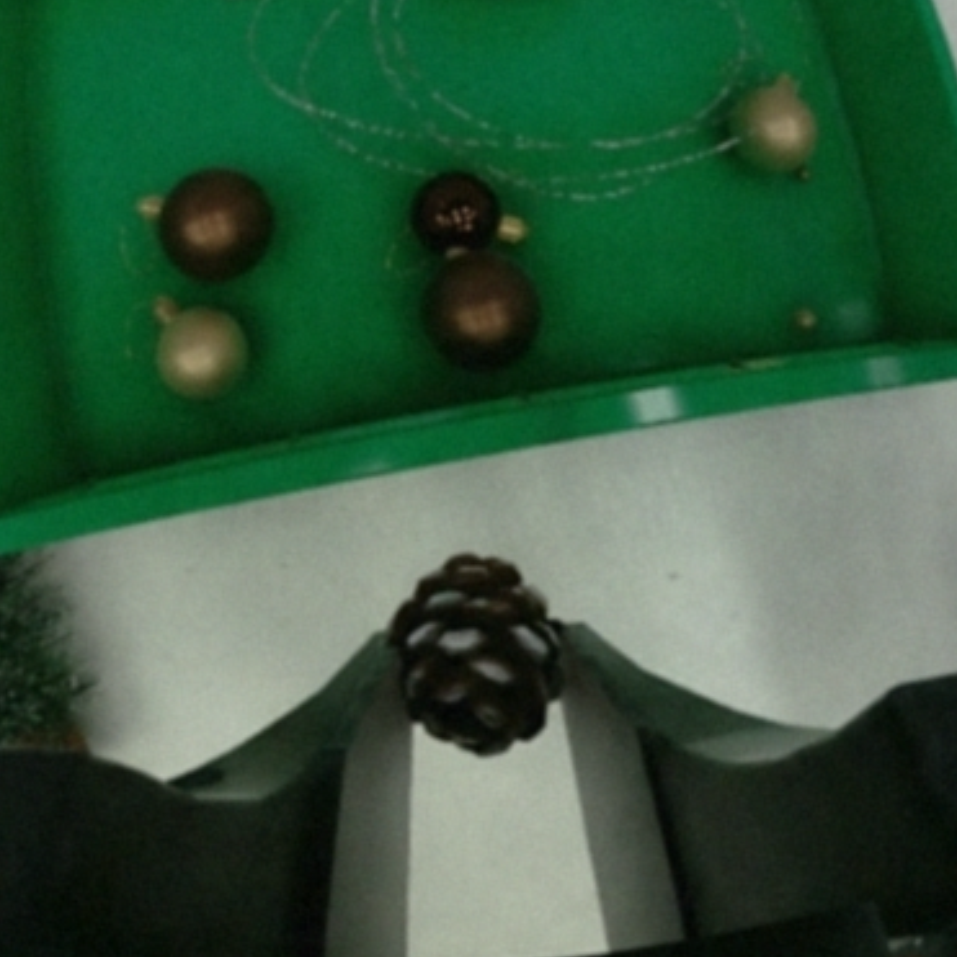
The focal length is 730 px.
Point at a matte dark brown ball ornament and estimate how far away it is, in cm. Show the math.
Location: (478, 310)
Opposite edges: (420, 291), (538, 330)
Size in the image = √((538 - 420)² + (330 - 291)²) = 124 px
Physical size ≈ 3.8 cm
Distance from the camera = focal length · physical size / size in the image = 730 · 3.8 / 124 = 22.4 cm
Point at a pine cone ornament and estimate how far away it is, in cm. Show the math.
Location: (504, 690)
Opposite edges: (413, 595), (545, 727)
Size in the image = √((545 - 413)² + (727 - 595)²) = 187 px
Physical size ≈ 3.4 cm
Distance from the camera = focal length · physical size / size in the image = 730 · 3.4 / 187 = 13.3 cm
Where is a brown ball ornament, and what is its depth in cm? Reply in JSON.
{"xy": [210, 236], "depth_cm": 20.2}
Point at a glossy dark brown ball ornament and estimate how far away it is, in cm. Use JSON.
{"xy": [468, 197], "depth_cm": 21.1}
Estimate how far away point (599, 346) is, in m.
0.250
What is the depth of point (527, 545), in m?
0.270
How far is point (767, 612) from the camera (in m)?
0.279
